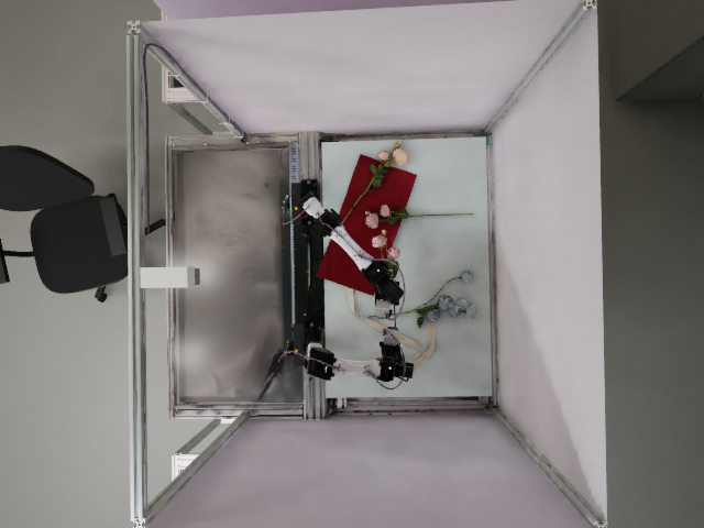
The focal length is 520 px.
Judging by depth only, is the point at (647, 74) nearer to the viewer than the pink flower @ (404, 215)? Return a boolean.
=> False
Which is farther away in this picture, the orange flower @ (398, 156) or the point at (51, 261)? Tell me briefly.
=> The point at (51, 261) is deeper.
The point at (367, 450) nearer to the lens than the grey-blue flower @ (448, 306)? Return a boolean.
=> True
How far into the scene is the point at (332, 227), counting from the camera (cm)? Tell me briefly.
=> Roughly 187 cm.
How much further away from here is the point at (297, 134) than the point at (469, 503) (cm)? Tell me briefly.
=> by 88 cm
